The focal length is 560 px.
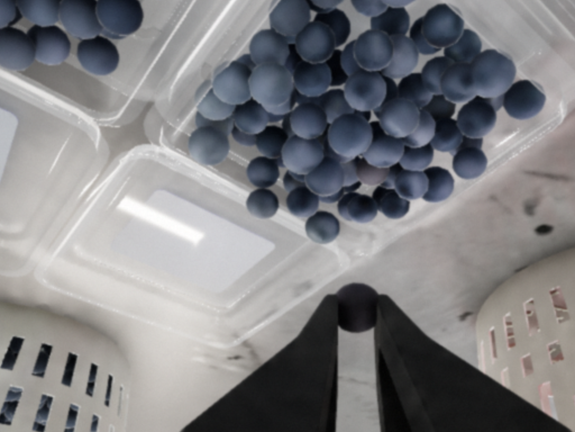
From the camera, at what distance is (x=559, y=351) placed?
1.181ft

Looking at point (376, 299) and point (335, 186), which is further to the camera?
point (335, 186)

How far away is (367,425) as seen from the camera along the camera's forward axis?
1.535ft

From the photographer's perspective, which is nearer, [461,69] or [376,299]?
[376,299]

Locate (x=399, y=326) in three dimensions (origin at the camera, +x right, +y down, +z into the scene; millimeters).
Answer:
(24, 24, 118)

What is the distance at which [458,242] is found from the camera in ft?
0.941

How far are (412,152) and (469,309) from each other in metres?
0.165

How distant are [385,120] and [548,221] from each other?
0.452 feet

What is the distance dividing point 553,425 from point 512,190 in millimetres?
201

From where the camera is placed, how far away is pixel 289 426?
7.7 centimetres

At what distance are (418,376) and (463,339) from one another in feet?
0.941

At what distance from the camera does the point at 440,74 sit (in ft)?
0.615

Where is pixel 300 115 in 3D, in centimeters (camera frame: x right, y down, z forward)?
(0.5, -3.4, 19.4)

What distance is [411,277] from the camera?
310 millimetres

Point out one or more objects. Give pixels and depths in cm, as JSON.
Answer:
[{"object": "blueberry", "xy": [473, 119], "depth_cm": 19.2}]

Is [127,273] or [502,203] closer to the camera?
[502,203]

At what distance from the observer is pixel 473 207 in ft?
0.878

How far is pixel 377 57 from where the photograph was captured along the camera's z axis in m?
0.170
